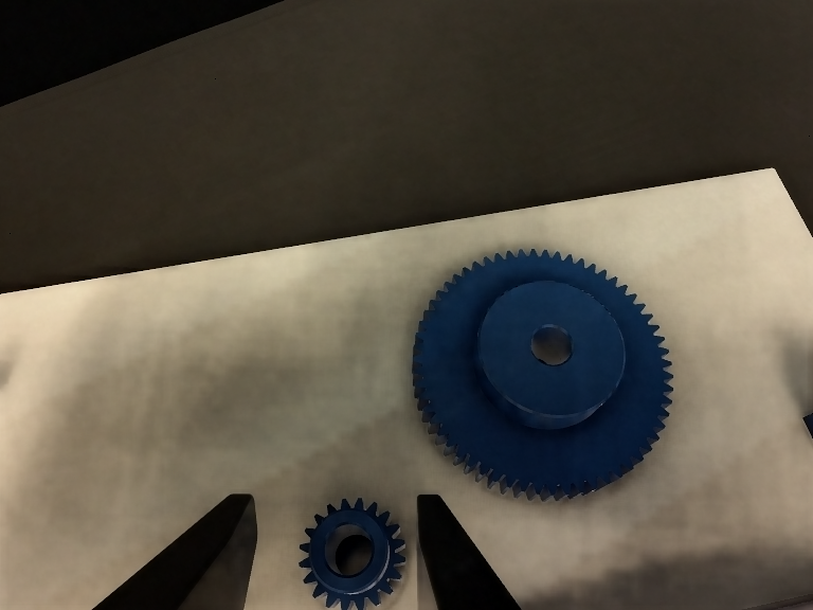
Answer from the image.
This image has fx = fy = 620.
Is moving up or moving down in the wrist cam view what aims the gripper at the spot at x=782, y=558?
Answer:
Down
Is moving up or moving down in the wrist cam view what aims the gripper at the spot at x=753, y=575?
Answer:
Down
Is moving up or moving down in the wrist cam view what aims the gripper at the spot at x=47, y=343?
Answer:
Up
